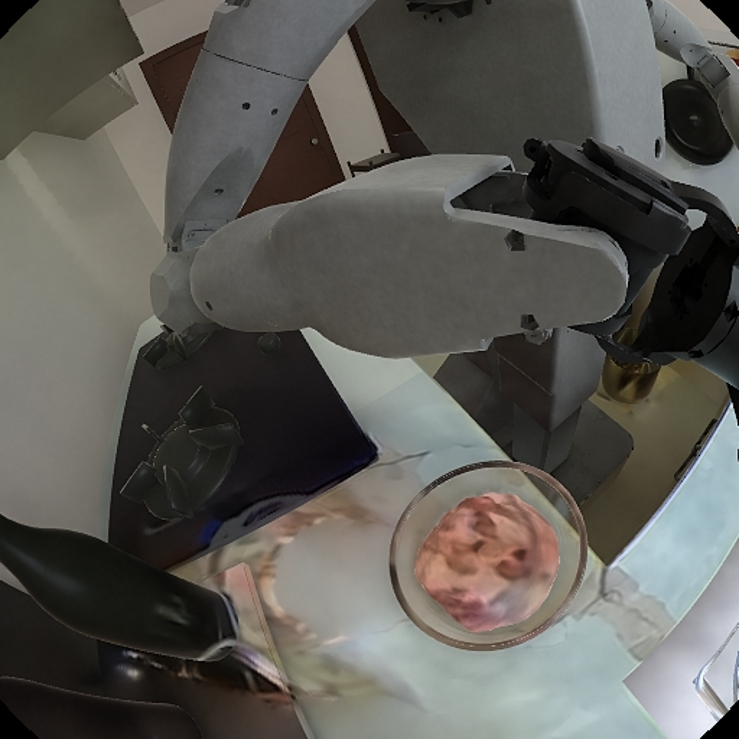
Which is farther out, the surface at <348, 22> or the surface at <95, 582>?
surface at <348, 22>
How far does the camera sit from the surface at <325, 285> in m? Roughly is fine.
0.17
Depth reading at the raw meat at <504, 559> in m? Roughly is fine.
0.22
What's the z-distance of the surface at <622, 298> from the camera in m? Roughly is fine.
0.08
What's the depth of the surface at <383, 279> in this frame in m? Roughly is fine.
0.14
Who's closer to the camera, the surface at <491, 243> or the surface at <179, 233>?
surface at <491, 243>
